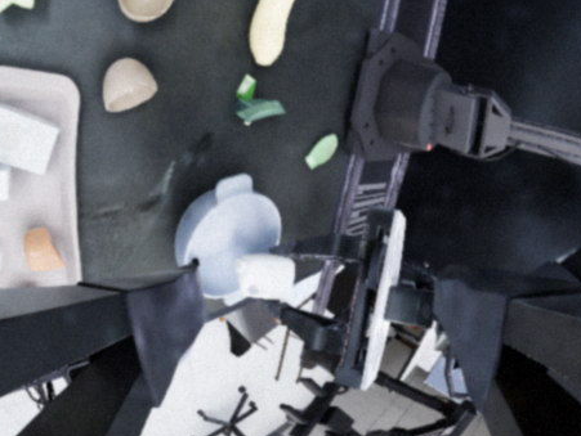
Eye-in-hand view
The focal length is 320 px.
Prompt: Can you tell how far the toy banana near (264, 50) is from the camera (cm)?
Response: Maybe 25.9 cm.

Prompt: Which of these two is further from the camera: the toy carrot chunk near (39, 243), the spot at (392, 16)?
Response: It would be the spot at (392, 16).

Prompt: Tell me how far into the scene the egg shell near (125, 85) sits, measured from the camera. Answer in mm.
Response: That's 188 mm.

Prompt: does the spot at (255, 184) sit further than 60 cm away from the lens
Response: No

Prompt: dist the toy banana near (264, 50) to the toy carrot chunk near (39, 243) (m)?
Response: approx 0.249 m

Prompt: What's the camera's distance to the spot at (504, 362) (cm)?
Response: It's 4.3 cm away.

